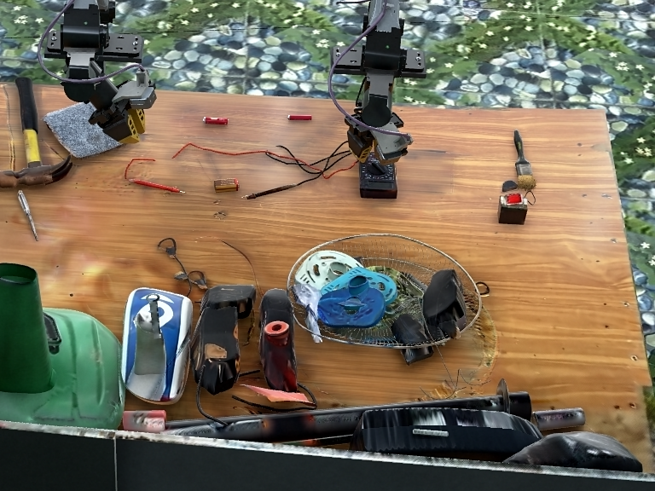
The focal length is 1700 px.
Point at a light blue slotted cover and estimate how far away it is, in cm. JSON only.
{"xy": [357, 283], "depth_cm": 311.5}
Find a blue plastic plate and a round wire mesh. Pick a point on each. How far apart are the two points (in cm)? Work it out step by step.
Blue plastic plate: at (333, 316), depth ≈ 306.5 cm
Round wire mesh: at (306, 291), depth ≈ 313.5 cm
Offset across the image ≈ 6.4 cm
Depth offset = 313.5 - 306.5 = 7.0 cm
Straight-line distance = √(offset across the image² + depth offset²) = √(6.4² + 7.0²) = 9.5 cm
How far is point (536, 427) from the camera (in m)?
2.848
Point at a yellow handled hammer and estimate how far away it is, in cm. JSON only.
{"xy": [34, 165], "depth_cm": 337.4}
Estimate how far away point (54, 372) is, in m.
2.886
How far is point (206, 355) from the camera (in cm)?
297.2
